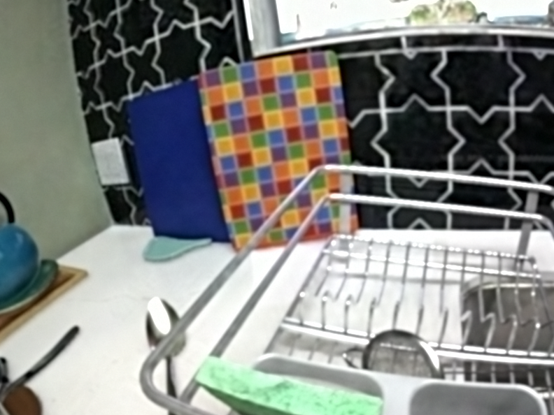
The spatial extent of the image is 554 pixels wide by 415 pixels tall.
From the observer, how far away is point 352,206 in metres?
0.581

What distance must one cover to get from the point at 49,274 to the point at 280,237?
18.60 inches

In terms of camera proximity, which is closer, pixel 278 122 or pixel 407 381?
pixel 407 381

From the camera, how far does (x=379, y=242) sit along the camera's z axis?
463 millimetres

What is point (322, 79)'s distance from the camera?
0.520m

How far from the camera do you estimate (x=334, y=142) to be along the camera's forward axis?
549 millimetres

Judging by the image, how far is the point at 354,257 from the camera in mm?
434

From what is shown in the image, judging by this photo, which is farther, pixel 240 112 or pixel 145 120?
pixel 145 120

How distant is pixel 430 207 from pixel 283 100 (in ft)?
0.925

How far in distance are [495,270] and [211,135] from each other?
46.7 centimetres

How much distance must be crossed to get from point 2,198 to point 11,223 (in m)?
0.052

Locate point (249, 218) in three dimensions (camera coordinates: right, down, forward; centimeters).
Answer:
(-4.8, 1.9, 58.7)

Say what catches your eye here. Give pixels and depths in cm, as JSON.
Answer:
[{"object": "dark metal utensil", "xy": [60, 344], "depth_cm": 39.9}, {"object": "small metal strainer", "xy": [381, 339], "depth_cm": 25.1}]

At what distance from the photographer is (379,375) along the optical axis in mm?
151

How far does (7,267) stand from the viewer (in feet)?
1.482

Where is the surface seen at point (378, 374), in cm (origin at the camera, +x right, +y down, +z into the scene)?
(5.0, 8.4, 15.2)

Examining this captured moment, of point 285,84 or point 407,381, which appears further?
point 285,84

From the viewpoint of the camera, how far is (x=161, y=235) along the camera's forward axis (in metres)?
0.726
